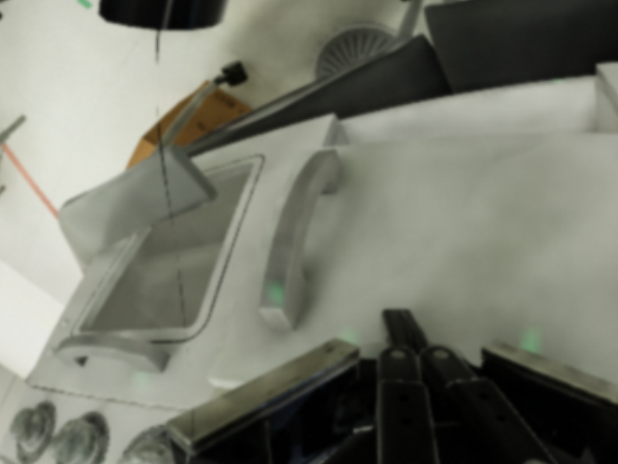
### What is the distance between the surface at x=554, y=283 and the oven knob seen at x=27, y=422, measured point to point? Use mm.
364 millimeters

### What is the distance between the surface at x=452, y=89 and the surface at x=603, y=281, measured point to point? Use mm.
338 millimeters

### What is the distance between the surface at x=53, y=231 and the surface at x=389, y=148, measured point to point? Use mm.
1727 millimeters

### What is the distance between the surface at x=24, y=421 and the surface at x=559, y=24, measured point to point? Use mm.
561 millimeters

